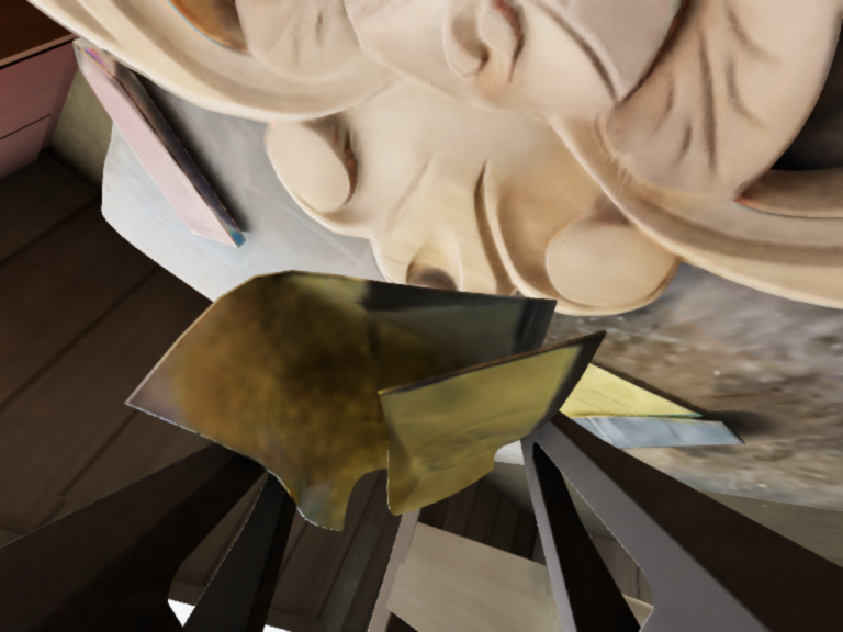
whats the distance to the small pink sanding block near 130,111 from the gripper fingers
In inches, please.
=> 7.3 in.
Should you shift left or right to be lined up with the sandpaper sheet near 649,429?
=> Right.
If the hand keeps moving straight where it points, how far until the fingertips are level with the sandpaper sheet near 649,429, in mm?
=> 70 mm.
